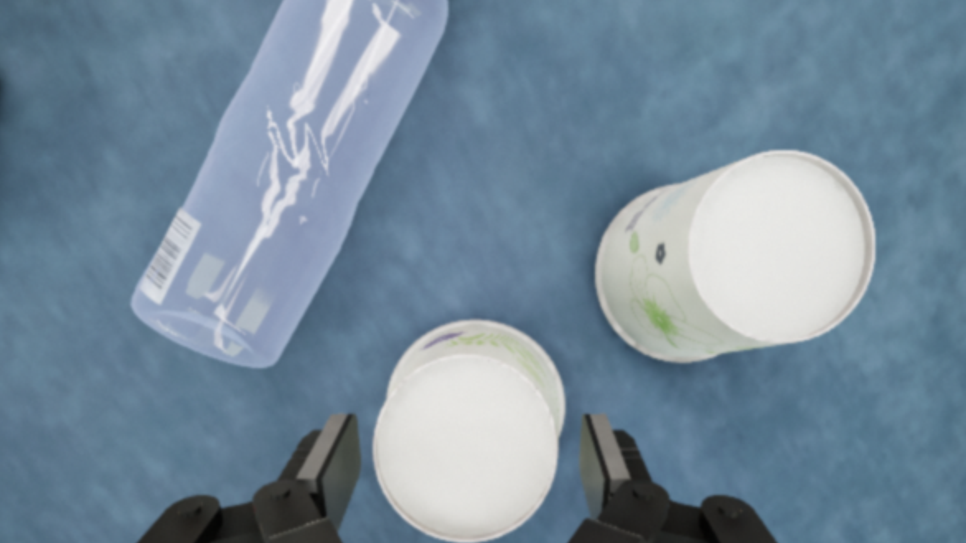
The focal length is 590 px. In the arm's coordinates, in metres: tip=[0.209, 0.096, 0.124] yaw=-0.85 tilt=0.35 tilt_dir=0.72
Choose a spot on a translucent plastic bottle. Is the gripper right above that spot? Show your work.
Translucent plastic bottle: pixel (226, 304)
Spot straight below the gripper: (476, 408)
Gap right in the picture ≈ -0.082 m
Gap up in the picture ≈ 0.041 m
Picture right, in the arm's axes = (cos(yaw), sin(yaw)) = (cos(-0.85), sin(-0.85)) = (0.660, -0.751)
Picture up, in the arm's axes = (-sin(yaw), cos(yaw)) = (0.751, 0.660)
Move = gap right × picture right + gap up × picture up = -0.082 × (0.660, -0.751) + 0.041 × (0.751, 0.660) = (-0.023, 0.089) m
Target = tip + move = (0.209, 0.096) + (-0.023, 0.089) = (0.186, 0.185) m
Length of the move = √((-0.023)² + 0.089²) = 0.092 m
Lined up (within 0.02 m)? 0.092 ≥ 0.02, so no
